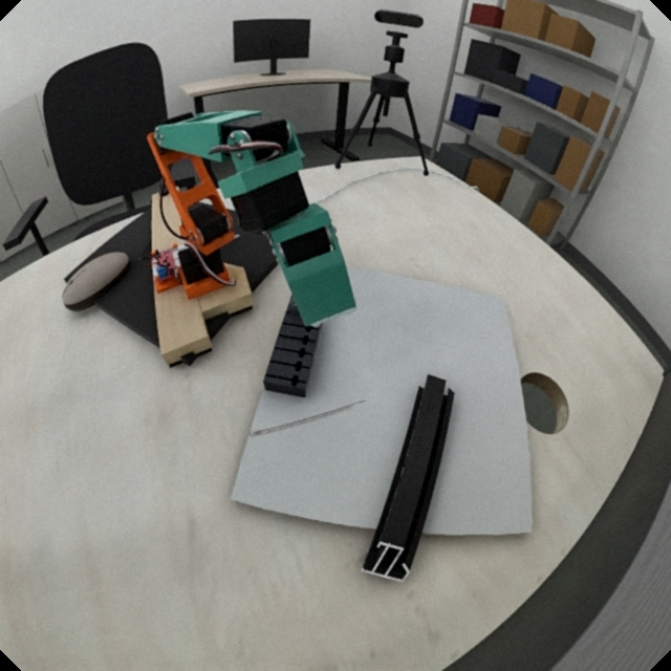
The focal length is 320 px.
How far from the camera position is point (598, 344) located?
1.208 ft

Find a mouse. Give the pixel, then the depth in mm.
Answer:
(96, 274), 326 mm

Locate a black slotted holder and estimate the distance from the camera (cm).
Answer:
[285, 355], 28.4 cm

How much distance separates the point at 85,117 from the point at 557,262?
140.2 cm

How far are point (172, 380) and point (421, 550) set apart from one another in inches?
11.22

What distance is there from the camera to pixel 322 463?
0.24 meters

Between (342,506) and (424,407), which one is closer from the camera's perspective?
(342,506)

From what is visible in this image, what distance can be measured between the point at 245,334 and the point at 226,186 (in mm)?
186

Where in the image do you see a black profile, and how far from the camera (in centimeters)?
[396, 525], 19.3 centimeters

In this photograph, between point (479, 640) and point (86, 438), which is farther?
point (86, 438)

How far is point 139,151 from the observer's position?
2.697 feet

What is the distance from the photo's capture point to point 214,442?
260mm

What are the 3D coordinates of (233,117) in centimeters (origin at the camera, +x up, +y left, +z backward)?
(15.0, 7.0, -17.5)

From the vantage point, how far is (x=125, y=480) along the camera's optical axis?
22.5 centimetres

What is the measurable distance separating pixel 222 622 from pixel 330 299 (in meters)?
0.27

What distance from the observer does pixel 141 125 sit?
76.2 centimetres

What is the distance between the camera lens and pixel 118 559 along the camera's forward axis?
7.08 inches

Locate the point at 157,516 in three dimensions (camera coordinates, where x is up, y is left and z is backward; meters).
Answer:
(-0.156, 0.153, -0.212)

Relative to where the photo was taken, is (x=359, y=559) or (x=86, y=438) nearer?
(x=359, y=559)

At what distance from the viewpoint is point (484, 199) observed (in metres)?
0.60
